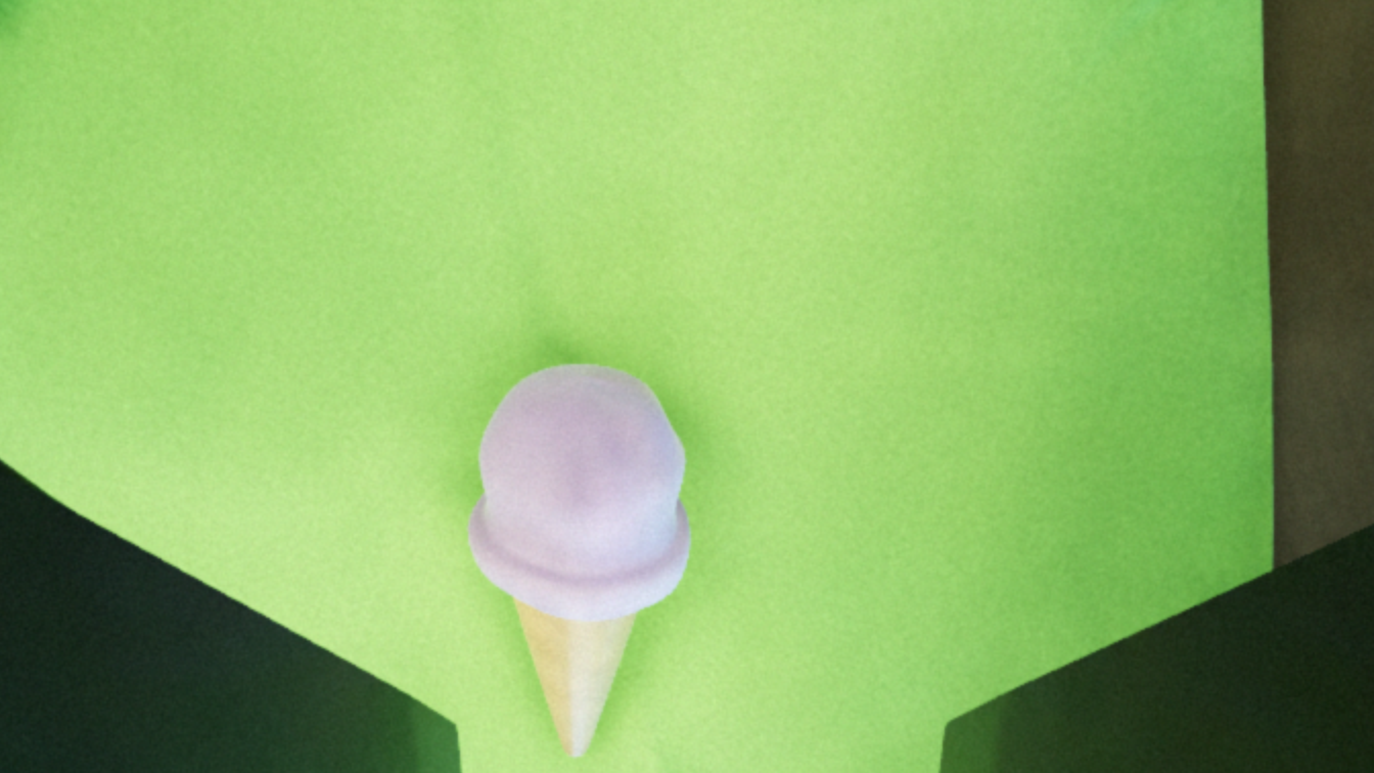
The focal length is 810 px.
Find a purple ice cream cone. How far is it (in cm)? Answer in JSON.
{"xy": [561, 487], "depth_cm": 12.6}
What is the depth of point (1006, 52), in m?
0.148
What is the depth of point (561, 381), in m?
0.134
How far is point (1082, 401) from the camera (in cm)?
16.7
